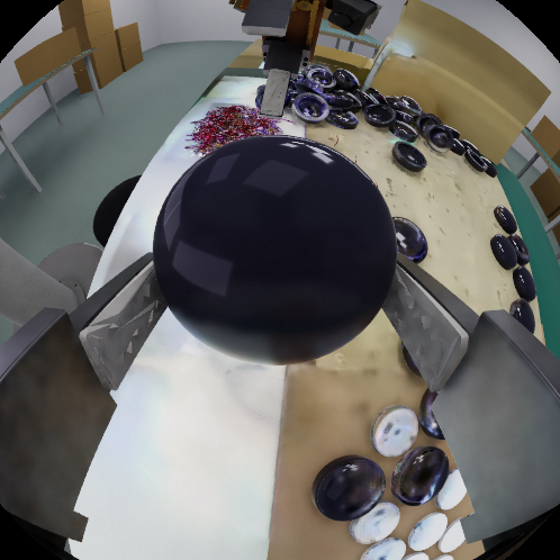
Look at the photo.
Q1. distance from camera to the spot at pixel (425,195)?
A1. about 31 centimetres

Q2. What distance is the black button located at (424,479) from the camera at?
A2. about 14 centimetres

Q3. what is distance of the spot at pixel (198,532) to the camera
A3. about 12 centimetres

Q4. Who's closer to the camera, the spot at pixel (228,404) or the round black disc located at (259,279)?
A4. the round black disc located at (259,279)

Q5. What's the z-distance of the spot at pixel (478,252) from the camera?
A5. about 28 centimetres

